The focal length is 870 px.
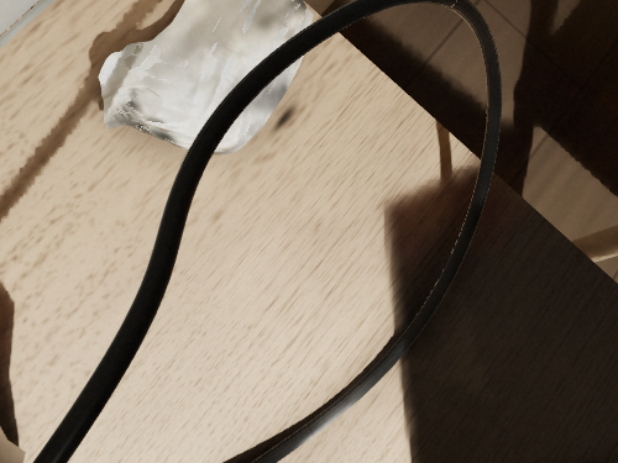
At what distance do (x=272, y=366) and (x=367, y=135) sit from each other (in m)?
0.083

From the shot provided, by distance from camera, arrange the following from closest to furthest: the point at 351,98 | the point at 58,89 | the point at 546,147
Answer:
the point at 58,89 → the point at 351,98 → the point at 546,147

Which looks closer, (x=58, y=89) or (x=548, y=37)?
(x=58, y=89)

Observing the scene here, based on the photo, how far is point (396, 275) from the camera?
28.2 cm

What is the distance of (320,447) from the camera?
264mm

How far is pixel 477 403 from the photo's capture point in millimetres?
281

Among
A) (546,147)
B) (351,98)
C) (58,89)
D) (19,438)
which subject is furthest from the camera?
(546,147)

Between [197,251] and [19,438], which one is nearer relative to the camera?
[19,438]

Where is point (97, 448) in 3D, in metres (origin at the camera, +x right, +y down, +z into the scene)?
(-0.060, 0.062, 0.248)

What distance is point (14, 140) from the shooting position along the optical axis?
0.850ft

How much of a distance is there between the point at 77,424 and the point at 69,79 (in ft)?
0.511

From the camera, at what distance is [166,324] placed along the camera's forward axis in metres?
0.260

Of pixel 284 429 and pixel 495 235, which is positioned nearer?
pixel 284 429

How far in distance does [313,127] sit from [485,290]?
0.079 metres

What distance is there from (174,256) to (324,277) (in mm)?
127

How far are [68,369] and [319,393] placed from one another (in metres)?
0.075

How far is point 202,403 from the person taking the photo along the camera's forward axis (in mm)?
258

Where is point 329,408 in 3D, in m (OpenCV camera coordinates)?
(0.006, 0.054, 0.264)

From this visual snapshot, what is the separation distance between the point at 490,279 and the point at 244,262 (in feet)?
0.275

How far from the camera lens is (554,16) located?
1234mm

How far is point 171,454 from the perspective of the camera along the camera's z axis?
25.3 centimetres

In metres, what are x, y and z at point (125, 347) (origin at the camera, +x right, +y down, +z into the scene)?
(-0.030, 0.019, 0.142)

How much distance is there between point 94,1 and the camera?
0.274 metres
